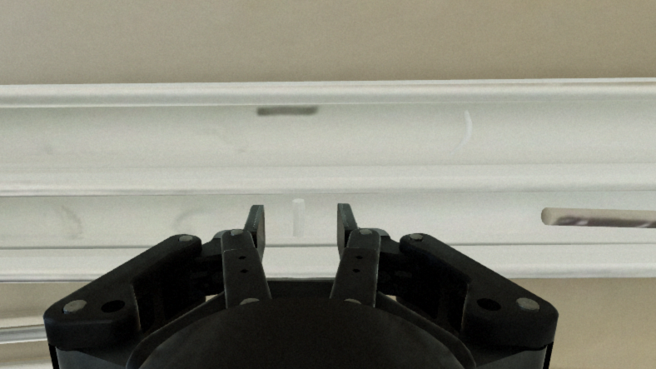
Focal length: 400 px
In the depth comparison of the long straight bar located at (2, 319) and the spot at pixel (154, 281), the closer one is the spot at pixel (154, 281).
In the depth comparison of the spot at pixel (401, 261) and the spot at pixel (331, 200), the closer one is the spot at pixel (401, 261).
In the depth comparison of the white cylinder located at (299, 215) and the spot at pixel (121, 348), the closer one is the spot at pixel (121, 348).
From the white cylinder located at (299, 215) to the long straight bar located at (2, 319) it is 21.1 centimeters.
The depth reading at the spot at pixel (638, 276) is 20.8 centimeters.
